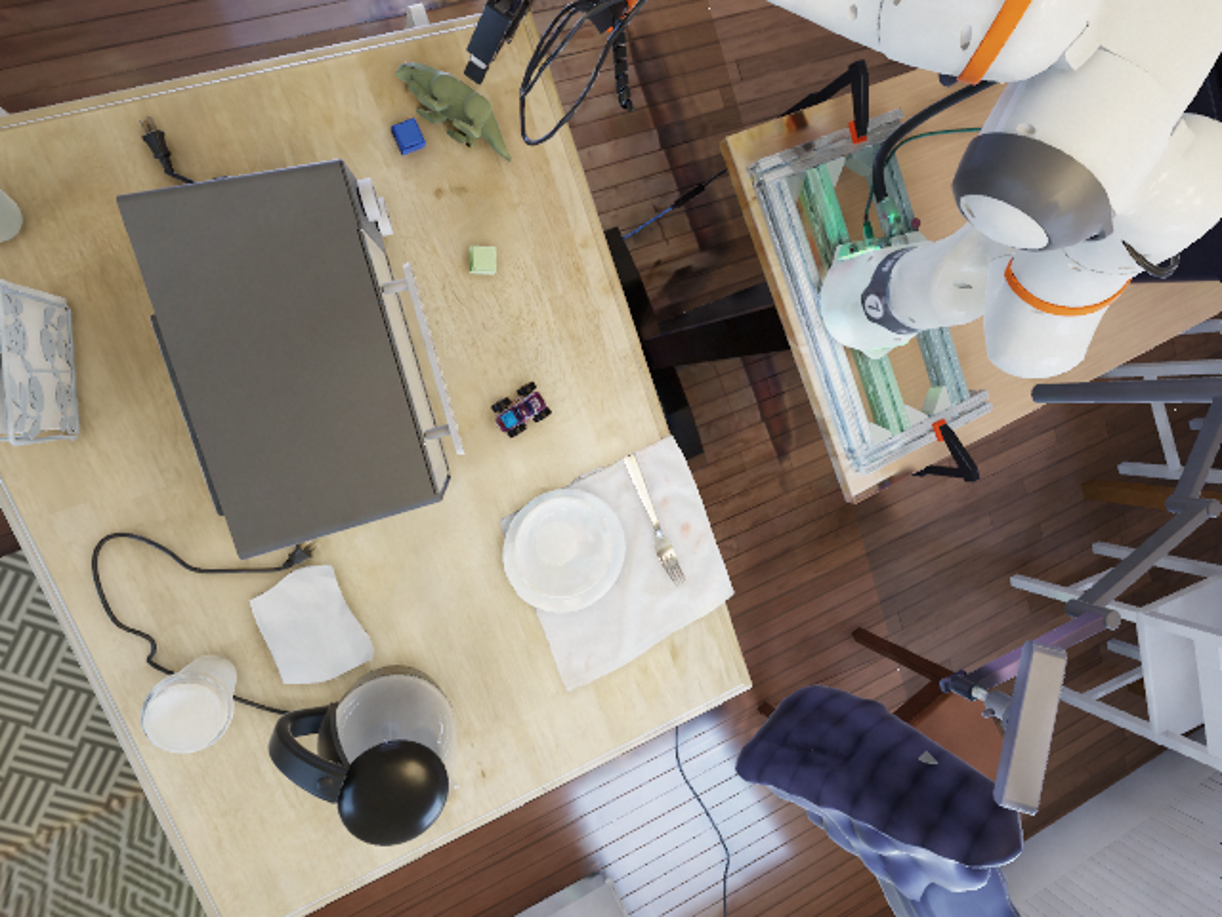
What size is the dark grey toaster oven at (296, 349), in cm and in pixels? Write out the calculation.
Physical size ≈ 35.6 cm
Opposite edges: (245, 174), (350, 529)
Apparent size = √((350 - 245)² + (529 - 174)²) = 370 px
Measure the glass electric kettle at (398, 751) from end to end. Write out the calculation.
Physical size ≈ 17.6 cm
Opposite edges: (312, 794), (455, 724)
Apparent size = √((455 - 312)² + (794 - 724)²) = 159 px
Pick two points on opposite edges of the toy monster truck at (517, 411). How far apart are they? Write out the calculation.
Physical size ≈ 7.0 cm
Opposite edges: (496, 424), (541, 397)
Apparent size = √((541 - 496)² + (424 - 397)²) = 52 px
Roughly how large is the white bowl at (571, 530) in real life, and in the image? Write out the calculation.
Physical size ≈ 13.7 cm
Opposite edges: (563, 496), (563, 597)
Apparent size = 597 - 496 = 101 px
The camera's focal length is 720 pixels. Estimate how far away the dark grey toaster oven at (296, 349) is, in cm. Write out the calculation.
Distance = focal length · physical size / apparent size = 720 · 35.6 / 370 = 69.3 cm
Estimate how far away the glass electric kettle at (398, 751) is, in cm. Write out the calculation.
Distance = focal length · physical size / apparent size = 720 · 17.6 / 159 = 79.7 cm
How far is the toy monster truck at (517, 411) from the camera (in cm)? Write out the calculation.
Distance = focal length · physical size / apparent size = 720 · 7.0 / 52 = 96.9 cm
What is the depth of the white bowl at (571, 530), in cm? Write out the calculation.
Distance = focal length · physical size / apparent size = 720 · 13.7 / 101 = 97.7 cm
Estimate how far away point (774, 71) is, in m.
2.039
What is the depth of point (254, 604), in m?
0.881
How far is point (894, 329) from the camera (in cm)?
100.9
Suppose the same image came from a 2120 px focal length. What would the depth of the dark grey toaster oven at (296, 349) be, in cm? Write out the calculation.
Distance = focal length · physical size / apparent size = 2120 · 35.6 / 370 = 204.0 cm
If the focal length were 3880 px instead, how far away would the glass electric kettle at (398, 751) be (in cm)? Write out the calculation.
Distance = focal length · physical size / apparent size = 3880 · 17.6 / 159 = 429.5 cm
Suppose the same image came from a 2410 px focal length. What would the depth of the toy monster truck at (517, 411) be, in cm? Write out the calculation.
Distance = focal length · physical size / apparent size = 2410 · 7.0 / 52 = 324.4 cm
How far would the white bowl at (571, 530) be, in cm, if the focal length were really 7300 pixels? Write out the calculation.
Distance = focal length · physical size / apparent size = 7300 · 13.7 / 101 = 990.2 cm
